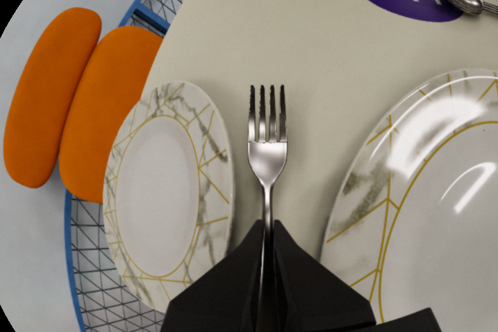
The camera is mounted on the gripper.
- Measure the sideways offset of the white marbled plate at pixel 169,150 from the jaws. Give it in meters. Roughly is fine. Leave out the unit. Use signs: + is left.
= +0.10
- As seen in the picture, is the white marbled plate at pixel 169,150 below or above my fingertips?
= above
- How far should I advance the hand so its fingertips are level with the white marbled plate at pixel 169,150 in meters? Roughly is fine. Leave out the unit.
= 0.10
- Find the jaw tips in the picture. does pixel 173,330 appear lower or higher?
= lower
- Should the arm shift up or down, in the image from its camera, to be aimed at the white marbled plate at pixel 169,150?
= up
